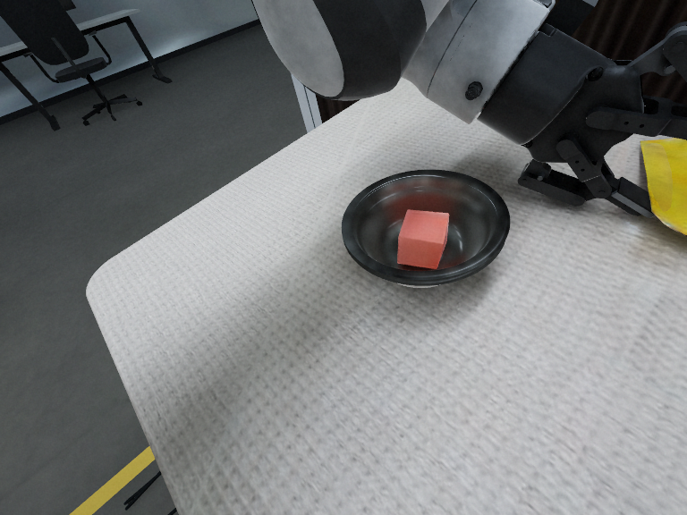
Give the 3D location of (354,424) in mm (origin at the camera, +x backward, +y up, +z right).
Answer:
(-196, -113, 8)

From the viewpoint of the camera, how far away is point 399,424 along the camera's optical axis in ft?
0.626

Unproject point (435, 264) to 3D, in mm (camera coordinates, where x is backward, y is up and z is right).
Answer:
(-245, -6, 78)

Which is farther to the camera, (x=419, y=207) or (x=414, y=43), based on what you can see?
(x=419, y=207)

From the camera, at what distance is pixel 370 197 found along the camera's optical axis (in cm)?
27.7

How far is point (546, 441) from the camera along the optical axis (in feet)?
0.563

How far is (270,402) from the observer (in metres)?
0.215

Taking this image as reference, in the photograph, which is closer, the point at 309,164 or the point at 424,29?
the point at 424,29

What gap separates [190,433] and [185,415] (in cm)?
1.5

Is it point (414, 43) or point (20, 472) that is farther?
point (20, 472)

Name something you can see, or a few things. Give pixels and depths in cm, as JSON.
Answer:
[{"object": "red orange cube", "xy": [428, 237], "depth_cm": 23.0}, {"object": "steel bowl", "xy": [470, 228], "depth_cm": 26.0}]

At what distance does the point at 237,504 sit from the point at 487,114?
334mm

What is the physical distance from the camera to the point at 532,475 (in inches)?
6.42

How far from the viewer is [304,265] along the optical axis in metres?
0.297

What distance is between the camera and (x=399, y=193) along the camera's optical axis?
28.6 centimetres

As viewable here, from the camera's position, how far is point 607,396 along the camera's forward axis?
180mm

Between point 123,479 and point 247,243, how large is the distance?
1.002 m

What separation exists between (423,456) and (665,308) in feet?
0.670
